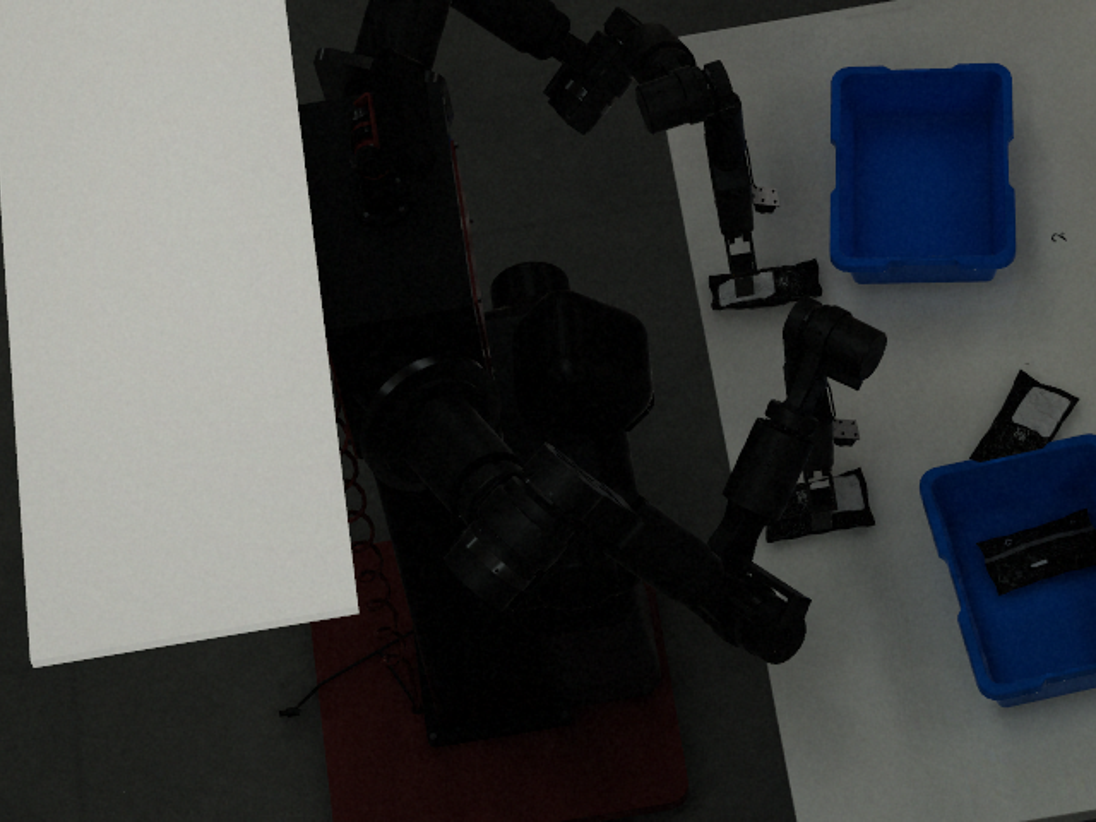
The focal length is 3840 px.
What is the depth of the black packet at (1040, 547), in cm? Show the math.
Actual size ≈ 6.5 cm
Edges: (1034, 527), (1049, 577)
Size in the image = √((1049 − 1034)² + (577 − 527)²) = 52 px
Distance from the camera = focal length × actual size / size in the image = 3840 × 6.5 / 52 = 480.0 cm
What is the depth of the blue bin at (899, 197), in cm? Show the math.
Actual size ≈ 21.5 cm
Edges: (835, 173), (1008, 173)
Size in the image = 1008 − 835 = 173 px
Distance from the camera = focal length × actual size / size in the image = 3840 × 21.5 / 173 = 477.2 cm
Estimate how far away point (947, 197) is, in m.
4.846
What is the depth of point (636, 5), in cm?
578.8
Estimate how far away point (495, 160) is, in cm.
565.7
